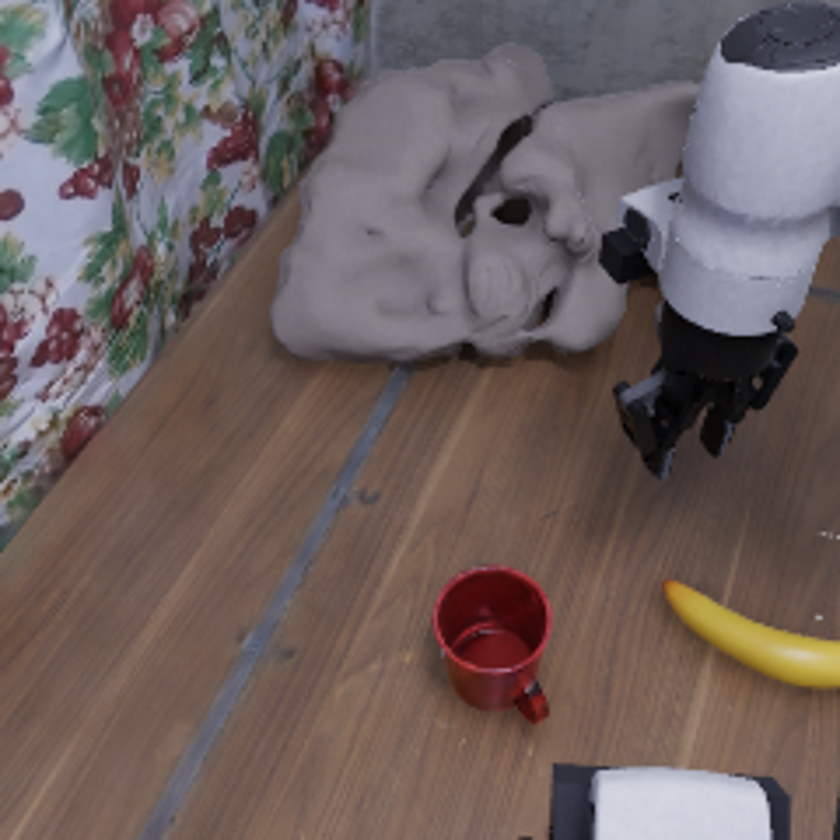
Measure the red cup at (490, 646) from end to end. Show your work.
Physical size ≈ 11.2 cm
Endpoints: (488, 709), (494, 563)
Size in the image = √((494 − 488)² + (709 − 563)²) = 146 px
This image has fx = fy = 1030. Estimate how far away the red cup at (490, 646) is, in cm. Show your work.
Distance = focal length × physical size / size in the image = 1030 × 11.2 / 146 = 79.0 cm
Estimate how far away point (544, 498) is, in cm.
96.3
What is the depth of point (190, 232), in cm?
117.8
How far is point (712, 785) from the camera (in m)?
0.38
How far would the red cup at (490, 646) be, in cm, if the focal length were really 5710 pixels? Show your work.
Distance = focal length × physical size / size in the image = 5710 × 11.2 / 146 = 438.0 cm
